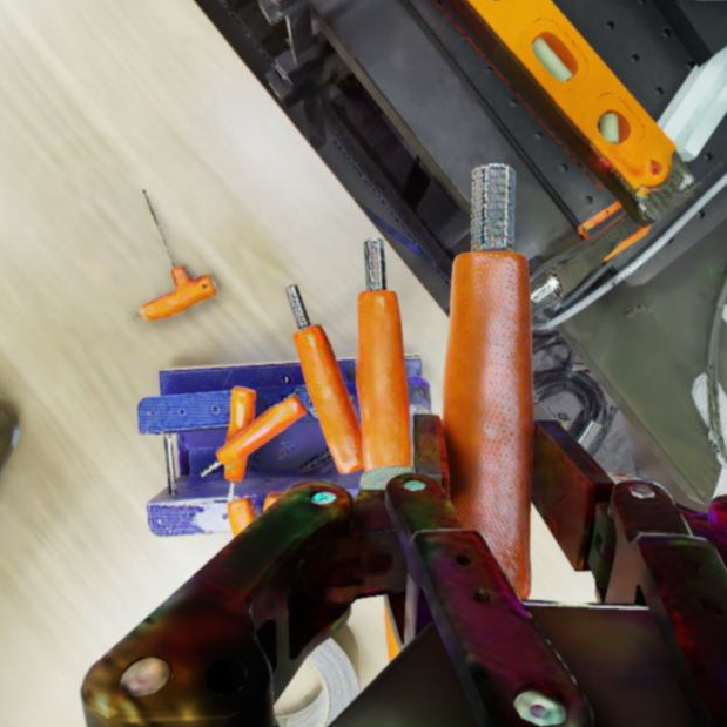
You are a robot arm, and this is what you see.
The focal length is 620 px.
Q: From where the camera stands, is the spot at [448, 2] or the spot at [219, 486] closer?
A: The spot at [448, 2] is nearer.
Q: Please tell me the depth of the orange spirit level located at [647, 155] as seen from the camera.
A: Maybe 35.9 cm.
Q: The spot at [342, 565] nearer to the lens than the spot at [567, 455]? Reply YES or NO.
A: YES.
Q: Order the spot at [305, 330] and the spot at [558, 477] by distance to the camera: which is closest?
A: It's the spot at [558, 477].
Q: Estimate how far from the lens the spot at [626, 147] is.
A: That's 35.9 cm.
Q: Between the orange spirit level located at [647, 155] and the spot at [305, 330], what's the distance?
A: Estimated: 22.6 cm.
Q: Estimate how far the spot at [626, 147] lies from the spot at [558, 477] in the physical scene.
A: Best guess: 28.0 cm.
